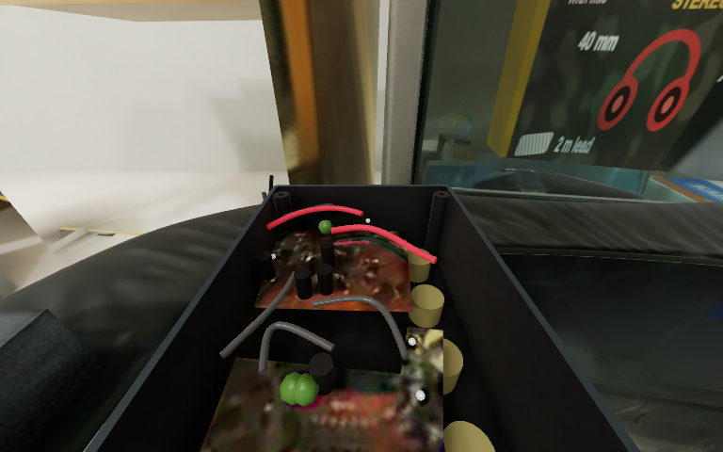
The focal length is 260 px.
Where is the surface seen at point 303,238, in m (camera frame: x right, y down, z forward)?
(-0.029, 0.006, 0.127)

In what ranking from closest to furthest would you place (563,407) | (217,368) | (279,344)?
(563,407) → (217,368) → (279,344)

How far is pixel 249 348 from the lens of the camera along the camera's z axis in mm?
101

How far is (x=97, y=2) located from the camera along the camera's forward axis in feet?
1.58

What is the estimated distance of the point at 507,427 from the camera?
0.254ft

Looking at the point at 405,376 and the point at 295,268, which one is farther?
the point at 295,268

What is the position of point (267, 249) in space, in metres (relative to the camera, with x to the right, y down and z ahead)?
(-0.044, 0.011, 0.120)

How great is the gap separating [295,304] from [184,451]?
44 millimetres

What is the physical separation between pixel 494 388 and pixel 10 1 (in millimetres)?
926

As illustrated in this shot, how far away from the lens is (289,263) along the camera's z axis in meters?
0.11

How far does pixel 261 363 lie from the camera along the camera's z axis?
64 millimetres

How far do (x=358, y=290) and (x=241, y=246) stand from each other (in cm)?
4.6

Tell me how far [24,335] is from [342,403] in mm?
95

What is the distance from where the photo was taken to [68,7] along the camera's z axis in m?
0.58

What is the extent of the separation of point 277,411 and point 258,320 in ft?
0.08

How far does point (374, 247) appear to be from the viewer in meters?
0.12

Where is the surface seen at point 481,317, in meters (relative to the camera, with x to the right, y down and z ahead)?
(0.044, 0.034, 0.094)

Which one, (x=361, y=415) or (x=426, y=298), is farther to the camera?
(x=426, y=298)

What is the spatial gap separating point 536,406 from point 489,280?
3.6 cm

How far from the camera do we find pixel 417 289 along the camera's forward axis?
0.11 m

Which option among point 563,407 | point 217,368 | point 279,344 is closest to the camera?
point 563,407

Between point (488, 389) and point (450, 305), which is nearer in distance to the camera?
point (488, 389)

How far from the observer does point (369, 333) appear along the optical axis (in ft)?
0.36
